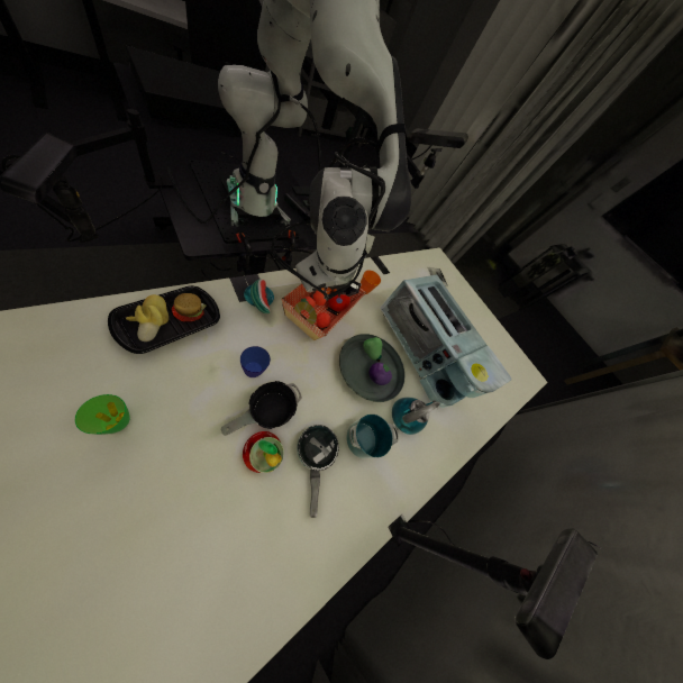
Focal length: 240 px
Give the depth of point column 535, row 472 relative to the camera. 133.9 centimetres
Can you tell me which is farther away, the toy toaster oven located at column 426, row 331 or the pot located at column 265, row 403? The toy toaster oven
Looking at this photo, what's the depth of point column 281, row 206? 106.8 centimetres
